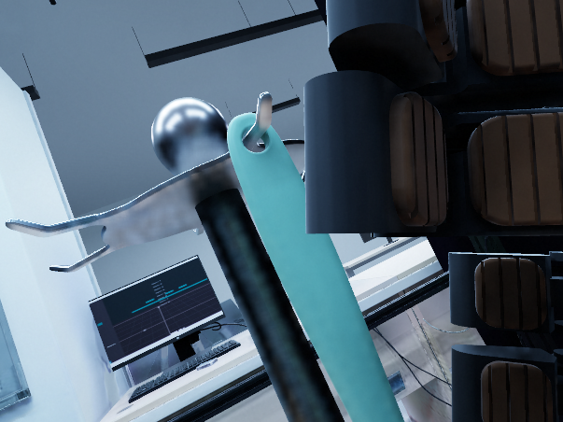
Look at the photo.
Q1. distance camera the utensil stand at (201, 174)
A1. Roughly 4.6 in.

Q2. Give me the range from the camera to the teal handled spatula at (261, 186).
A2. Roughly 4.1 in.

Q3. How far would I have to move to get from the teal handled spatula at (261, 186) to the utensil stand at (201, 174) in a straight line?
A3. Roughly 0.9 in.

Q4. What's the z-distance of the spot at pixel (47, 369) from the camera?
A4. Roughly 52.2 in.

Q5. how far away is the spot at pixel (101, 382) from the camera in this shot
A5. Roughly 62.9 in.

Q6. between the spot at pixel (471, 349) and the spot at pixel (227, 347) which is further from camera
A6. The spot at pixel (227, 347).

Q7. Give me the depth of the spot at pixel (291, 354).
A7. Roughly 5.6 in.

